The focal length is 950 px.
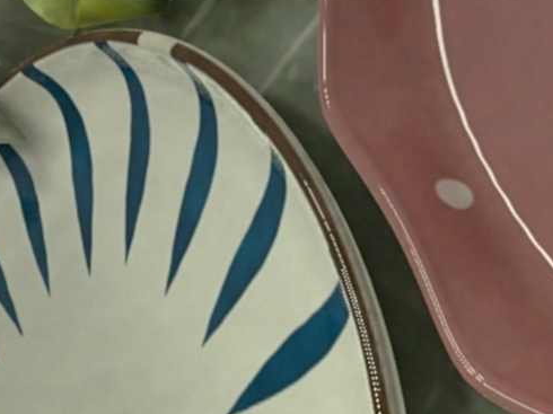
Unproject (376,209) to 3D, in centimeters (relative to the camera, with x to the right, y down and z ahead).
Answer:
(1.8, 0.0, 16.7)

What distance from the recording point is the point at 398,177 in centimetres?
13.6

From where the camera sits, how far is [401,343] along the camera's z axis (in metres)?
0.158

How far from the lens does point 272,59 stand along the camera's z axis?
19.4 cm

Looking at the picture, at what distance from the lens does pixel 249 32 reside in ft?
0.659

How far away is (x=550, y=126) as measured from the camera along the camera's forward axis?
13.2 cm

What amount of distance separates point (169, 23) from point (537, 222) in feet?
0.390

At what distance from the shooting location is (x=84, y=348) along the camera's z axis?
0.710ft

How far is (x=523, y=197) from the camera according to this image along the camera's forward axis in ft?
0.437

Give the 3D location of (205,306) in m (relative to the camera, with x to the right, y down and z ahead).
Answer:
(-0.014, 0.019, 0.185)

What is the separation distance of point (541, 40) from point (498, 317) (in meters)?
0.041

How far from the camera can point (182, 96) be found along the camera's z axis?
194 millimetres

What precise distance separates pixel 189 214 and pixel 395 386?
0.234ft

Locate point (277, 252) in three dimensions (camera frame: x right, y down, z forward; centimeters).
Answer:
(0.0, 0.8, 17.1)

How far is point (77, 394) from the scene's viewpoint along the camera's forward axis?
21.6 centimetres
